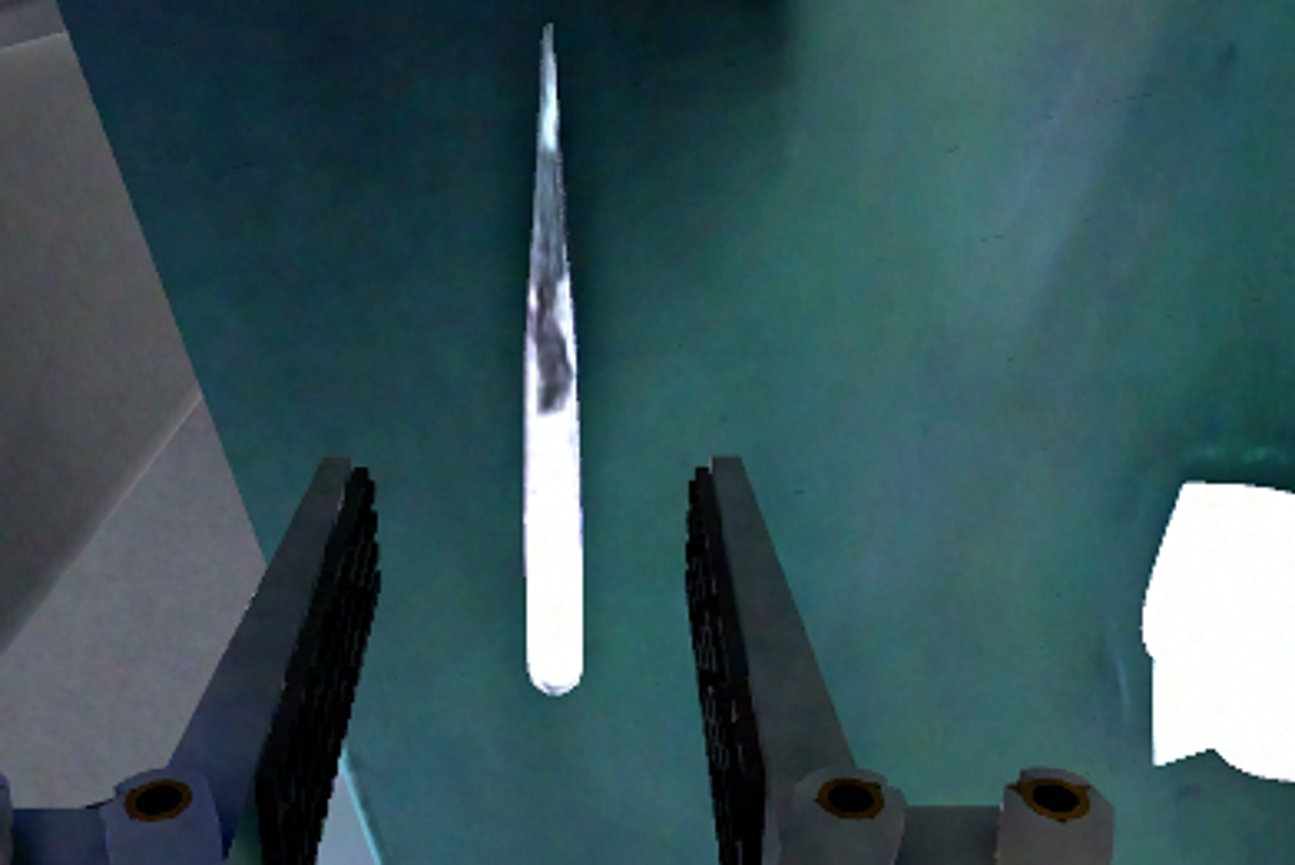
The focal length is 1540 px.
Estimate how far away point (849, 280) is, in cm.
27.9
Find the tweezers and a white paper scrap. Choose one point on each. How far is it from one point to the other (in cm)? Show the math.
Tweezers: at (551, 366), depth ≈ 27.6 cm
White paper scrap: at (1280, 621), depth ≈ 29.9 cm
Gap in the image plane ≈ 15.0 cm
Depth gap = 29.9 - 27.6 = 2.3 cm
Distance = √(gap in the image plane² + depth gap²) = √(15.0² + 2.3²) = 15.2 cm
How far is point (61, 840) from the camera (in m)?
0.140
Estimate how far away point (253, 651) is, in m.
0.169
